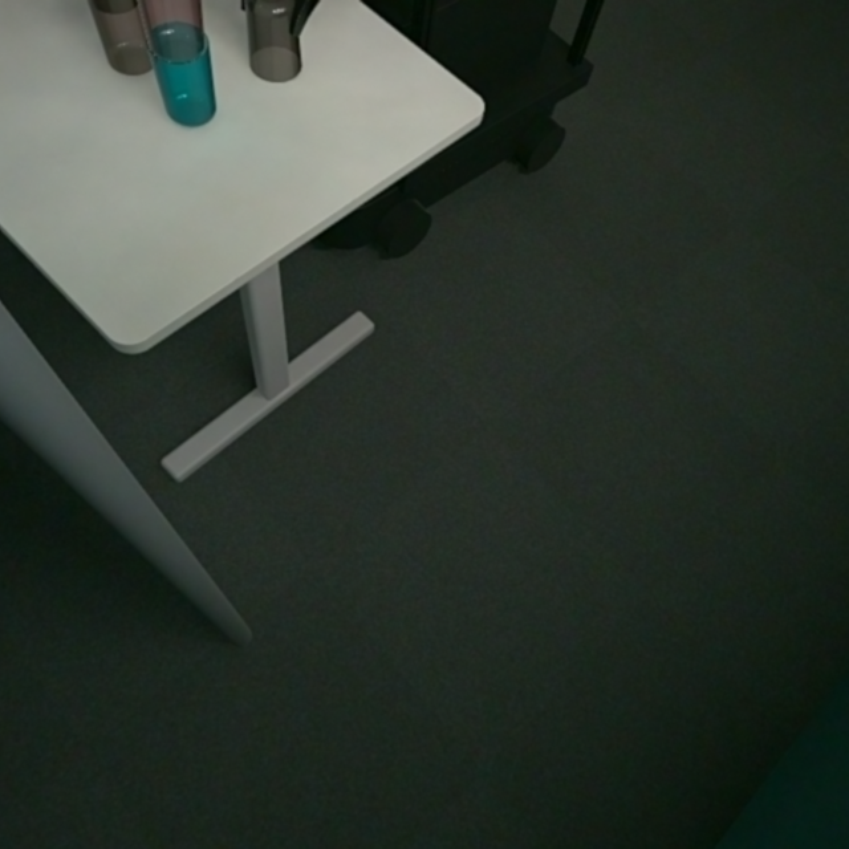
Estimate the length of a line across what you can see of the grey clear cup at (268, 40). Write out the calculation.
True size: about 6.6 cm
Edge pixels: (248, 42), (299, 38)
Size in the image = sqrt((299 - 248)^2 + (42 - 38)^2) = 51 px
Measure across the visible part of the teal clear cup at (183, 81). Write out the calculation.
True size: about 6.4 cm
Edge pixels: (158, 84), (213, 78)
Size in the image = sqrt((213 - 158)^2 + (84 - 78)^2) = 55 px
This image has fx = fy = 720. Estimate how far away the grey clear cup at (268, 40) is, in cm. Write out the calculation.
Distance from the camera = focal length * true size / size in the image = 720 * 6.6 / 51 = 93.2 cm
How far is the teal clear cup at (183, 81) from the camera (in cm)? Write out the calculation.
Distance from the camera = focal length * true size / size in the image = 720 * 6.4 / 55 = 83.8 cm
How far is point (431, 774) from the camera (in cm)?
131.9
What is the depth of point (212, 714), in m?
1.310
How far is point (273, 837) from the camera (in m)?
1.243
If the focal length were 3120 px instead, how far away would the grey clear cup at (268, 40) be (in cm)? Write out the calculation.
Distance from the camera = focal length * true size / size in the image = 3120 * 6.6 / 51 = 403.8 cm
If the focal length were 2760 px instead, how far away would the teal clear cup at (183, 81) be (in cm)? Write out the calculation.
Distance from the camera = focal length * true size / size in the image = 2760 * 6.4 / 55 = 321.2 cm
